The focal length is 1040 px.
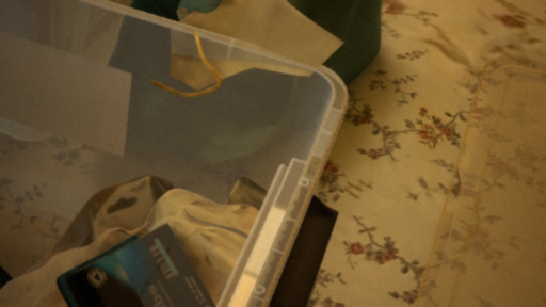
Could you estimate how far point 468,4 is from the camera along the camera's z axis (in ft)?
4.281

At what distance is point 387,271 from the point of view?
1020 mm

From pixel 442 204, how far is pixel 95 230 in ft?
1.185

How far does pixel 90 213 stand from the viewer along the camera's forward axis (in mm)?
960

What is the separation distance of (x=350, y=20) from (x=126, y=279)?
456 mm

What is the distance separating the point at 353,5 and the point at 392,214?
218 millimetres

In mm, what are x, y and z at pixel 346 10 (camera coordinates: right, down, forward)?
(74, -146, 1058)

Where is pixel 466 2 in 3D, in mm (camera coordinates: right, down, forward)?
(243, -189, 1308)

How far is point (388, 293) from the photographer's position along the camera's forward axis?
1002 millimetres

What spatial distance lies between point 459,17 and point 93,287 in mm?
688

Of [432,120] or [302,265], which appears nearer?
[302,265]

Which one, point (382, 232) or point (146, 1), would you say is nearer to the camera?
point (146, 1)

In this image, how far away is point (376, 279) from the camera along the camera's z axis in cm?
101.2

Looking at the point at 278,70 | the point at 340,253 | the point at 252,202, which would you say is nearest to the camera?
the point at 278,70

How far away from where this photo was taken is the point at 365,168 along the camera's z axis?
1.102 meters

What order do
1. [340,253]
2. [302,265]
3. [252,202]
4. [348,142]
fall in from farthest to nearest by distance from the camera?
[348,142] → [340,253] → [252,202] → [302,265]

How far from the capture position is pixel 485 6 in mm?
1306

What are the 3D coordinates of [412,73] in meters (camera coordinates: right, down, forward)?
(0.160, -0.093, 1.200)

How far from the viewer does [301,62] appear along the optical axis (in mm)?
869

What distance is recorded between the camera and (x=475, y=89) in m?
1.213

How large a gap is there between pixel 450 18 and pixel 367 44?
160 mm

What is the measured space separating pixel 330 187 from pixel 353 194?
26 millimetres

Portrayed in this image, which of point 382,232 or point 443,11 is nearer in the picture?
point 382,232
